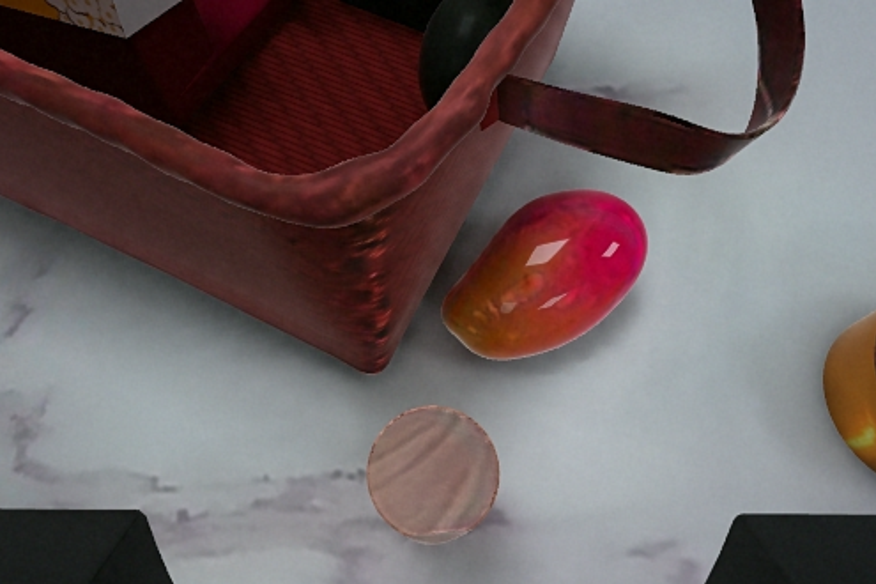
The real-world width of the wooden cylinder @ (407, 480) is close to 1.7 inches.
Measured point to point, the wooden cylinder @ (407, 480) and the red basket @ (285, 153) are 9.1 inches apart.
